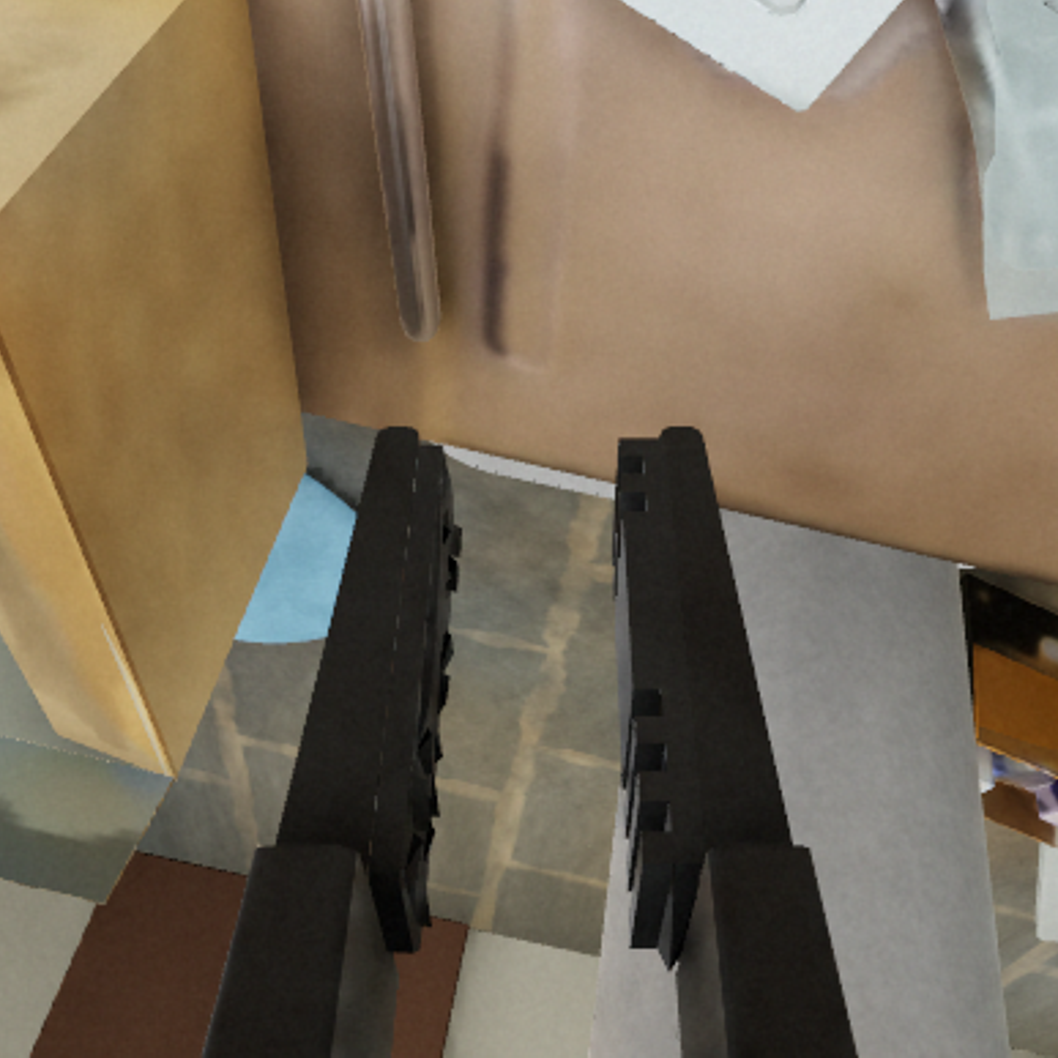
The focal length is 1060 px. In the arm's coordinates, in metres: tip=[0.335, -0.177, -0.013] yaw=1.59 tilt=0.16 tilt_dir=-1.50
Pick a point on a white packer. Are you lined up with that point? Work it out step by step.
White packer: pixel (807, 34)
Going straight down, the gripper lands at: (638, 43)
Offset right in the picture ≈ 0.024 m
Offset up in the picture ≈ 0.007 m
Picture right, in the arm's axes = (cos(yaw), sin(yaw)) = (cos(1.59), sin(1.59)) = (-0.019, 1.000)
Picture up, in the arm's axes = (-sin(yaw), cos(yaw)) = (-1.000, -0.019)
Move = offset right * picture right + offset up * picture up = 0.024 * (-0.019, 1.000) + 0.007 * (-1.000, -0.019) = (-0.007, 0.024) m
Goal = tip + move = (0.335, -0.177) + (-0.007, 0.024) = (0.328, -0.153) m
Length of the move = sqrt((-0.007)^2 + 0.024^2) = 0.025 m
Lined up (within 0.02 m)? 0.025 >= 0.02, so no
